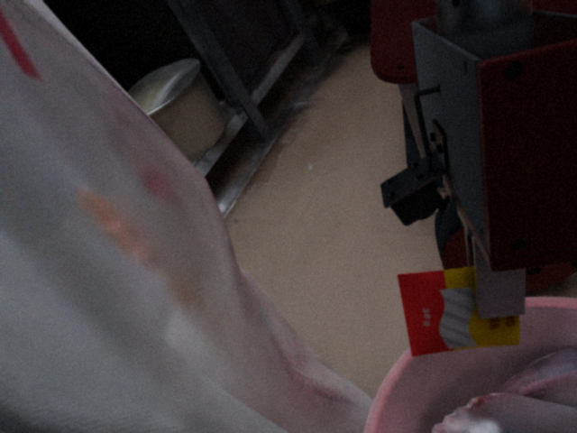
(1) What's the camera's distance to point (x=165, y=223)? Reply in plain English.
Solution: Maybe 34.9 cm.
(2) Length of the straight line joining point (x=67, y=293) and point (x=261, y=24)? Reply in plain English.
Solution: roughly 112.5 cm
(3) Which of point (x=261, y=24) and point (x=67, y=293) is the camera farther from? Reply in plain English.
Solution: point (x=261, y=24)
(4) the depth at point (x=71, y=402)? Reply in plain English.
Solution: 30.9 cm.
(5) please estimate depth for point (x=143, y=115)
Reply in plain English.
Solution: 32.9 cm, roughly.
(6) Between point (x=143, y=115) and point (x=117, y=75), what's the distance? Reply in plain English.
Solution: Looks like 116.9 cm.
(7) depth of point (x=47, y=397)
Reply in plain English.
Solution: I'd estimate 29.9 cm.
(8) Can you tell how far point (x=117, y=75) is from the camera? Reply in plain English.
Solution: 135.4 cm, roughly.
